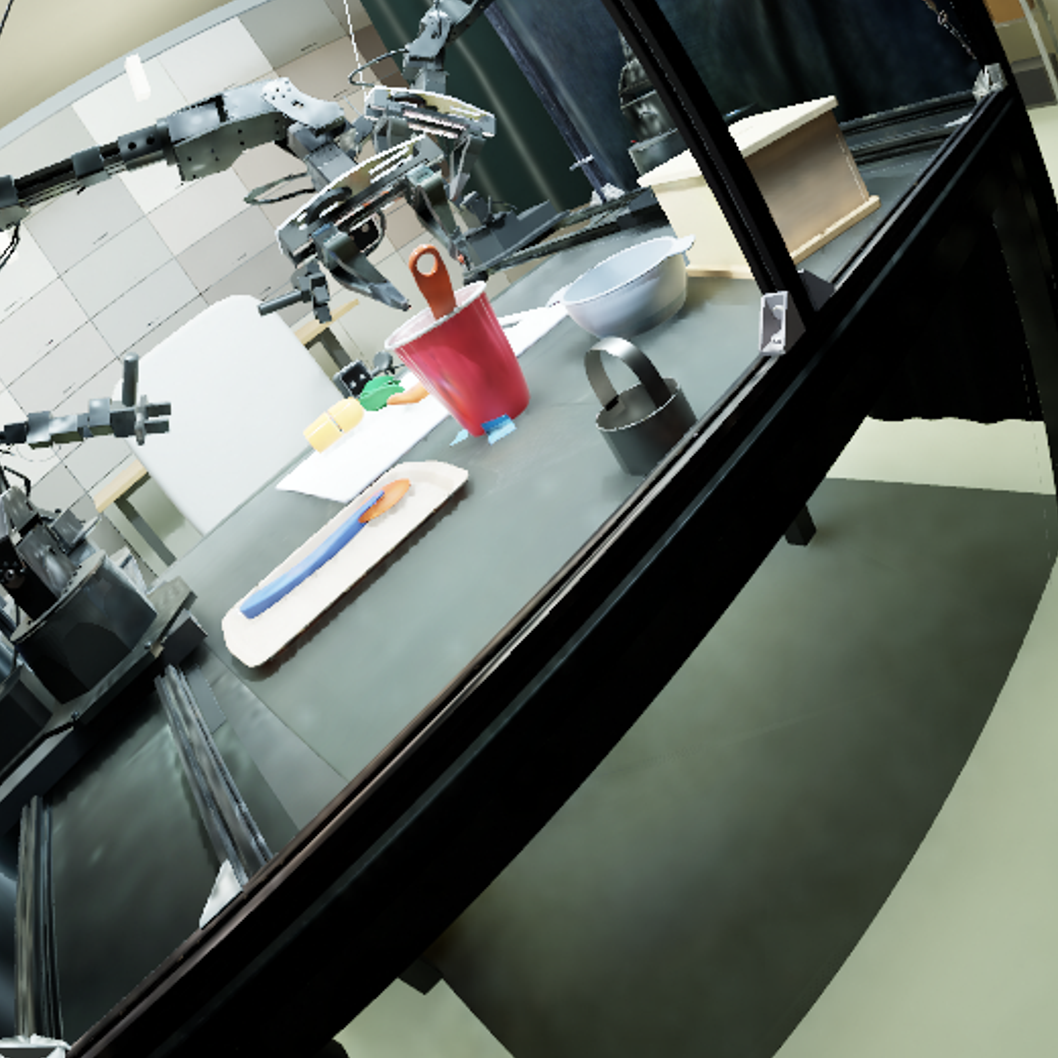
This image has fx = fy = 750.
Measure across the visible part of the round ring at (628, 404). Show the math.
Real span ≈ 5.5 cm
Edges: (596, 423), (673, 378)
Apparent span = √((673 − 596)² + (423 − 378)²) = 89 px
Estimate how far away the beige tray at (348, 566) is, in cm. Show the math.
Real span ≈ 22.6 cm
Edges: (232, 653), (443, 463)
Apparent span = √((443 − 232)² + (653 − 463)²) = 284 px
Distance from the camera = focal length × real span ÷ apparent span = 750 × 22.6 ÷ 284 = 59.7 cm
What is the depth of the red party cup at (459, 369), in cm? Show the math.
Real span ≈ 7.9 cm
Edges: (427, 389), (508, 340)
Apparent span = √((508 − 427)² + (389 − 340)²) = 95 px
Distance from the camera = focal length × real span ÷ apparent span = 750 × 7.9 ÷ 95 = 62.4 cm
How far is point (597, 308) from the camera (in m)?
0.613
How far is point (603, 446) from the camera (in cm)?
49.4
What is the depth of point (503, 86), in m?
1.285
